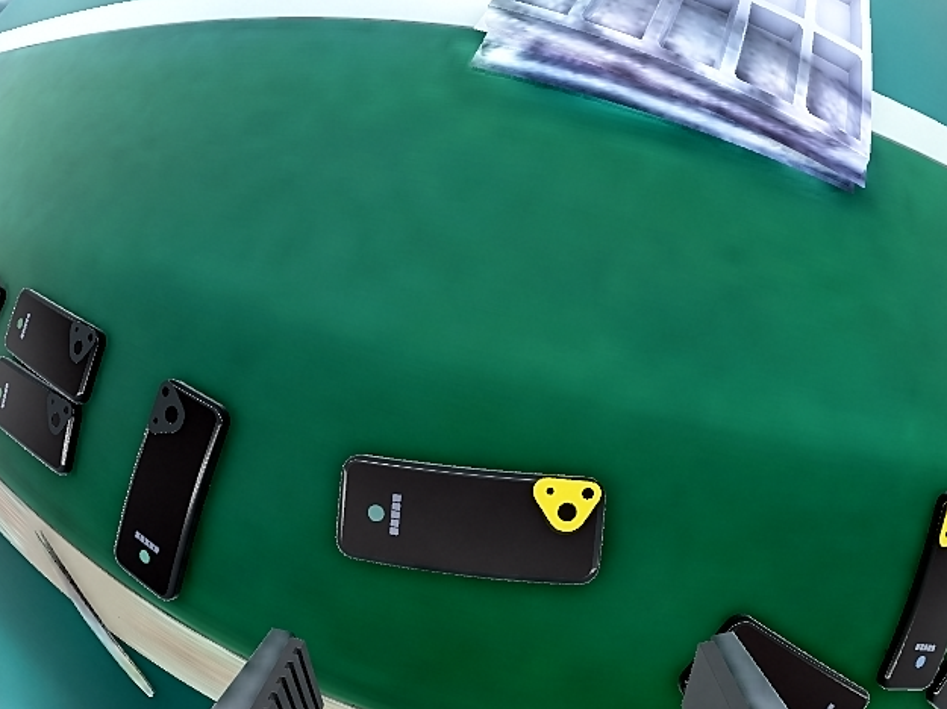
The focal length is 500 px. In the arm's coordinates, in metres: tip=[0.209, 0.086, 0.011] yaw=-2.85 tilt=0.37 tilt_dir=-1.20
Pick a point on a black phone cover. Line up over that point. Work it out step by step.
Black phone cover: pixel (156, 479)
Spot straight below the gripper: (514, 551)
Offset right in the image ~ -0.181 m
Offset up in the image ~ 0.015 m
Image right, in the arm's axes = (cos(yaw), sin(yaw)) = (cos(-2.85), sin(-2.85)) = (-0.958, -0.287)
Image up, in the arm's axes = (-sin(yaw), cos(yaw)) = (0.287, -0.958)
Move = offset right * image right + offset up * image up = -0.181 * (-0.958, -0.287) + 0.015 * (0.287, -0.958) = (0.178, 0.038) m
Target = tip + move = (0.209, 0.086) + (0.178, 0.038) = (0.387, 0.124) m
Distance to move = sqrt(0.178**2 + 0.038**2) = 0.182 m
Lined up before the move (within 0.02 m)? 0.182 >= 0.02, so no
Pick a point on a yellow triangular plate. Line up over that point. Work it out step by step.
Yellow triangular plate: pixel (561, 491)
Spot straight below the gripper: (514, 551)
Offset right in the image ~ 0.019 m
Offset up in the image ~ 0.026 m
Image right, in the arm's axes = (cos(yaw), sin(yaw)) = (cos(-2.85), sin(-2.85)) = (-0.958, -0.287)
Image up, in the arm's axes = (-sin(yaw), cos(yaw)) = (0.287, -0.958)
Move = offset right * image right + offset up * image up = 0.019 * (-0.958, -0.287) + 0.026 * (0.287, -0.958) = (-0.011, -0.030) m
Target = tip + move = (0.209, 0.086) + (-0.011, -0.030) = (0.198, 0.056) m
Distance to move = sqrt((-0.011)**2 + (-0.030)**2) = 0.032 m
Lined up before the move (within 0.02 m)? 0.032 >= 0.02, so no
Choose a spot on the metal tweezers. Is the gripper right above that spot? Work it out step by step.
Metal tweezers: pixel (115, 647)
Spot straight below the gripper: (514, 551)
Offset right in the image ~ -0.226 m
Offset up in the image ~ -0.095 m
Image right, in the arm's axes = (cos(yaw), sin(yaw)) = (cos(-2.85), sin(-2.85)) = (-0.958, -0.287)
Image up, in the arm's axes = (-sin(yaw), cos(yaw)) = (0.287, -0.958)
Move = offset right * image right + offset up * image up = -0.226 * (-0.958, -0.287) + (-0.095) * (0.287, -0.958) = (0.189, 0.156) m
Target = tip + move = (0.209, 0.086) + (0.189, 0.156) = (0.398, 0.242) m
Distance to move = sqrt(0.189**2 + 0.156**2) = 0.245 m
Lined up (within 0.02 m)? 0.245 >= 0.02, so no
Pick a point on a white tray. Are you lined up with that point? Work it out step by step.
White tray: pixel (640, 18)
Spot straight below the gripper: (514, 551)
Offset right in the image ~ 0.074 m
Offset up in the image ~ 0.275 m
Image right, in the arm's axes = (cos(yaw), sin(yaw)) = (cos(-2.85), sin(-2.85)) = (-0.958, -0.287)
Image up, in the arm's axes = (-sin(yaw), cos(yaw)) = (0.287, -0.958)
Move = offset right * image right + offset up * image up = 0.074 * (-0.958, -0.287) + 0.275 * (0.287, -0.958) = (0.008, -0.285) m
Target = tip + move = (0.209, 0.086) + (0.008, -0.285) = (0.217, -0.199) m
Distance to move = sqrt(0.008**2 + (-0.285)**2) = 0.285 m
Lined up (within 0.02 m)? 0.285 >= 0.02, so no
